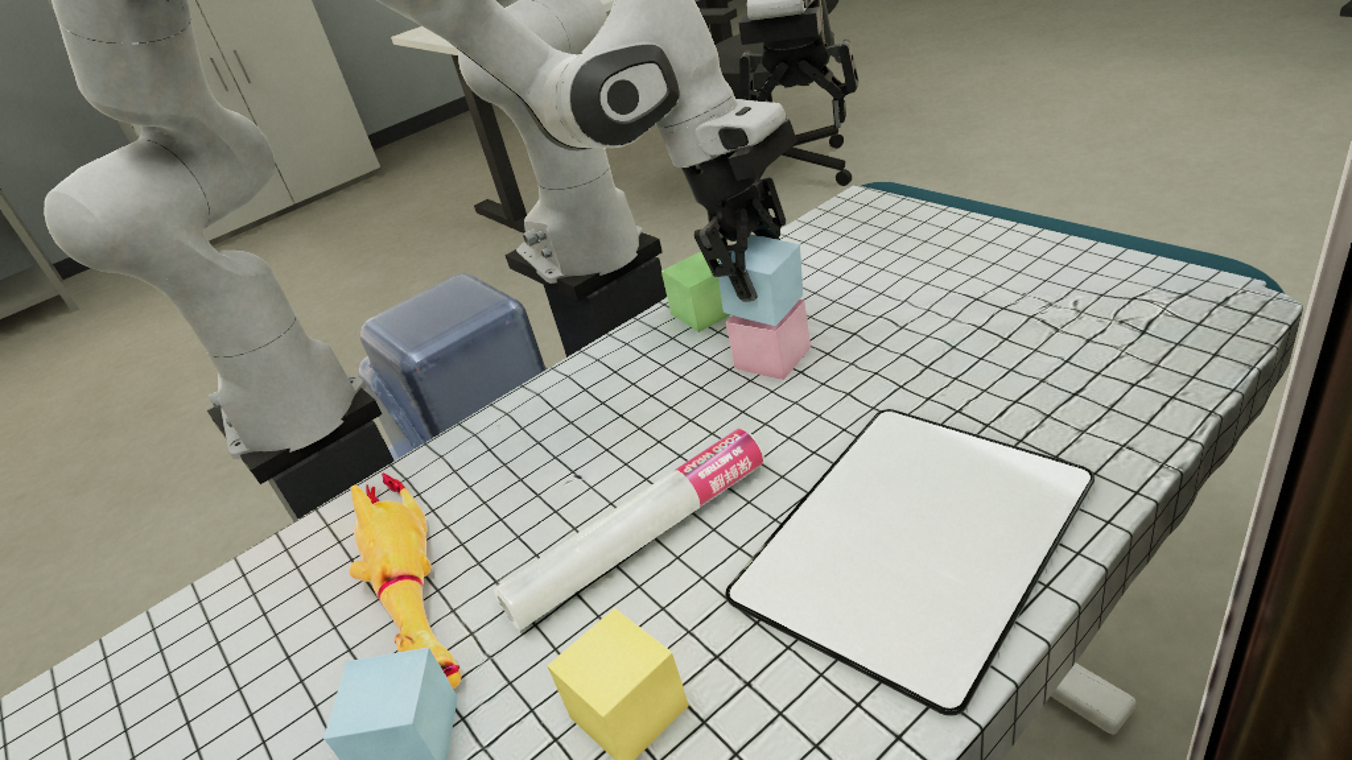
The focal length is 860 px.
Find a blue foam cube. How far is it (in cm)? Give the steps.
Pixel: (779, 269)
Opposite edges: (752, 320), (772, 239)
Size in pixels = sqrt((772 - 752)**2 + (320 - 239)**2) = 83 px
True size ~ 9.8 cm
Depth = focal length * true size / size in pixels = 860 * 9.8 / 83 = 101.5 cm
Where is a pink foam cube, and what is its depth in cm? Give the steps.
Pixel: (762, 354)
Opposite edges: (731, 352), (809, 336)
Size in pixels = sqrt((809 - 731)**2 + (352 - 336)**2) = 80 px
True size ~ 9.8 cm
Depth = focal length * true size / size in pixels = 860 * 9.8 / 80 = 105.3 cm
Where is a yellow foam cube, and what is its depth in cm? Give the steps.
Pixel: (615, 701)
Opposite edges: (577, 641), (665, 729)
Size in pixels = sqrt((665 - 577)**2 + (729 - 641)**2) = 124 px
True size ~ 9.9 cm
Depth = focal length * true size / size in pixels = 860 * 9.9 / 124 = 68.7 cm
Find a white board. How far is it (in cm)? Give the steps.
Pixel: (955, 511)
Opposite edges: (815, 484), (1025, 602)
Size in pixels = sqrt((1025 - 815)**2 + (602 - 484)**2) = 241 px
True size ~ 22.8 cm
Depth = focal length * true size / size in pixels = 860 * 22.8 / 241 = 81.4 cm
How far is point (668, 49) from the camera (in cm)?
85.4
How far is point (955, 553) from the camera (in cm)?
76.9
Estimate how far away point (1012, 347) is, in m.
1.002
